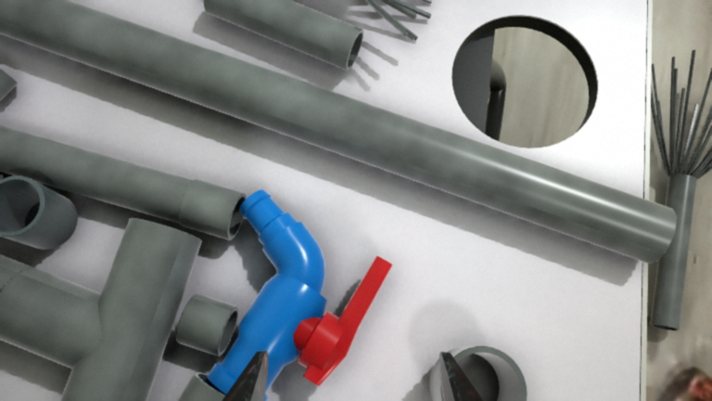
1. How far back from the lens is the blue tap at pixel 289,323? (in inches) Answer in JSON.
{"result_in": 8.9}
2. How far back from the lens is the short gray sleeve at pixel 500,359? (in inches) Answer in JSON.
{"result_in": 8.8}
3. How far back from the lens is the long gray pipe at pixel 639,240? (in inches) Answer in JSON.
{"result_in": 9.5}
